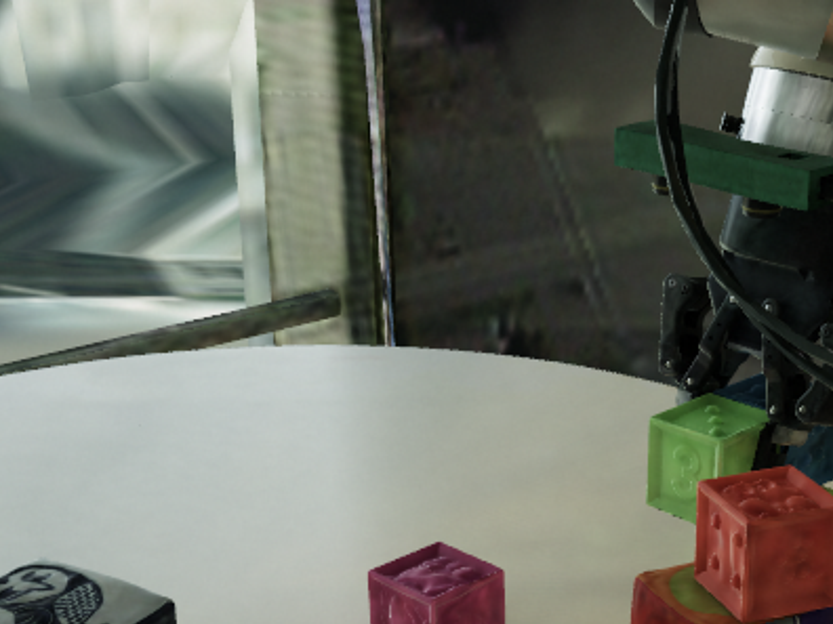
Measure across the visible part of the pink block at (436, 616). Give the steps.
Actual size ~ 7.4 cm
Opposite edges: (370, 618), (504, 614)
Size in the image = sqrt((504 - 370)**2 + (618 - 614)**2) = 134 px
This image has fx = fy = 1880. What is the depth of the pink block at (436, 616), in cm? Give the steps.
Distance from the camera = focal length * actual size / size in the image = 1880 * 7.4 / 134 = 103.8 cm
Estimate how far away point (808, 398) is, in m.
1.027
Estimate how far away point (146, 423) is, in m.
1.403
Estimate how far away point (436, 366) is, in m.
1.508
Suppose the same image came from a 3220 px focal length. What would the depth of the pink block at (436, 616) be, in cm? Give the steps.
Distance from the camera = focal length * actual size / size in the image = 3220 * 7.4 / 134 = 177.8 cm
